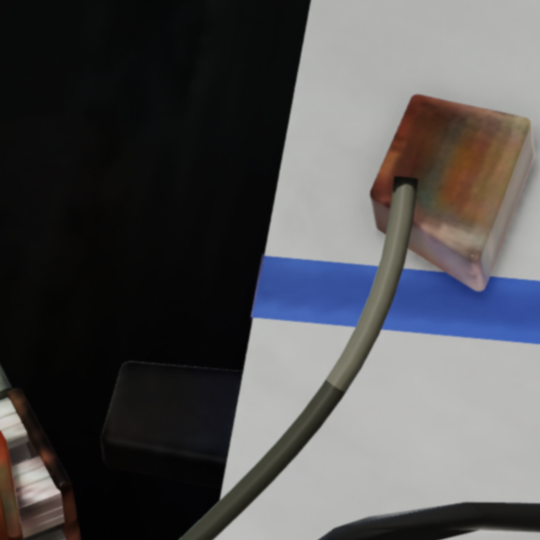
1. Compute the depth of the small brown block at (468,209) in camera coordinates. [cm]
approximately 91.3 cm
2. Compute the depth of pixel (394,515) in camera coordinates. [cm]
approximately 47.4 cm
3. Compute the depth of pixel (488,252) in camera coordinates. [cm]
approximately 91.0 cm
